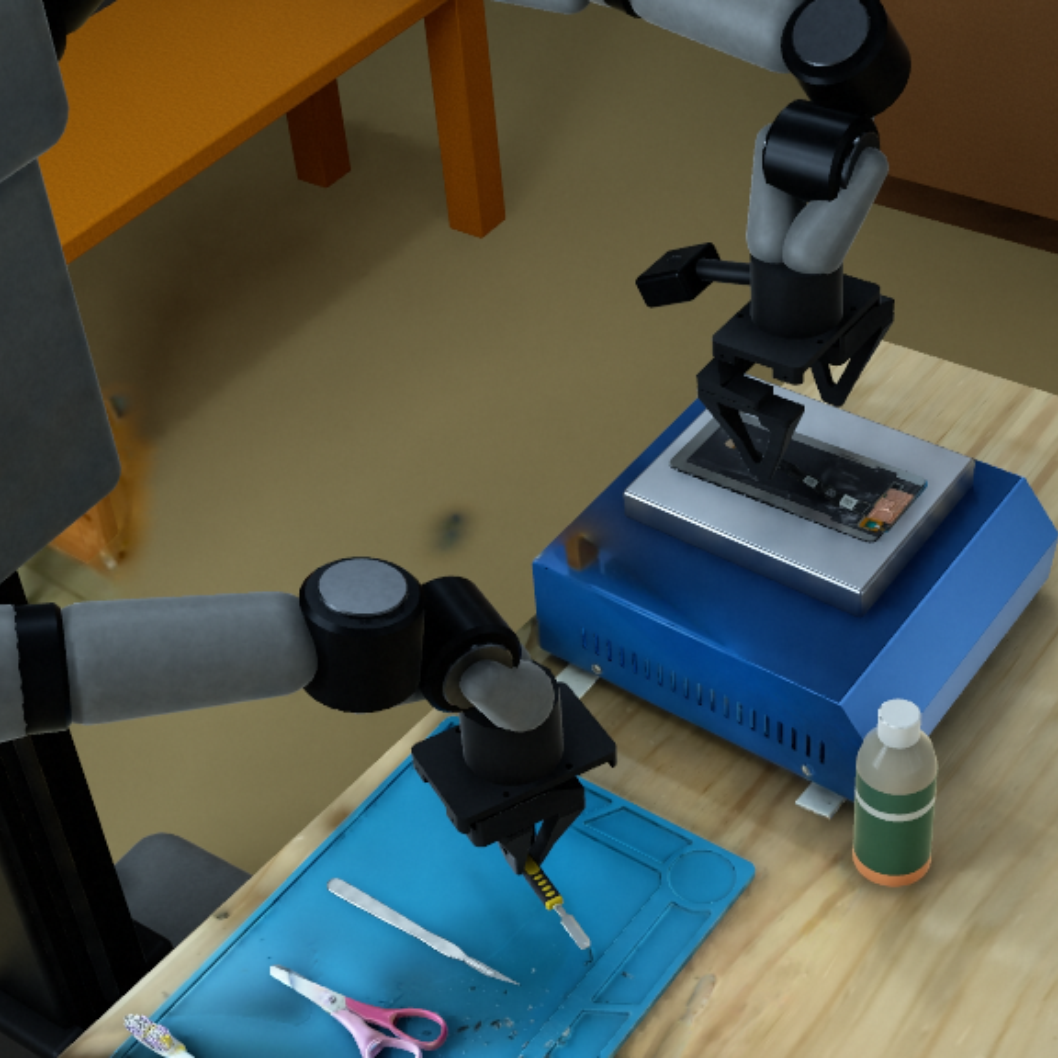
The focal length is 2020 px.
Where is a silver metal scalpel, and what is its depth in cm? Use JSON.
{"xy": [371, 908], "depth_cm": 124.7}
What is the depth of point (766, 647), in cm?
126.1
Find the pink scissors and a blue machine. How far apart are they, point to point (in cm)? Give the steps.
Pink scissors: at (373, 1042), depth ≈ 116.5 cm
Blue machine: at (926, 614), depth ≈ 127.7 cm
Difference in the image plane ≈ 42.2 cm
Depth difference = 127.7 − 116.5 = 11.2 cm
Straight-line distance = √(difference in the image plane² + depth difference²) = √(42.2² + 11.2²) = 43.7 cm
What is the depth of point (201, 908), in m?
2.012
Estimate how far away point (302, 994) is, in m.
1.207
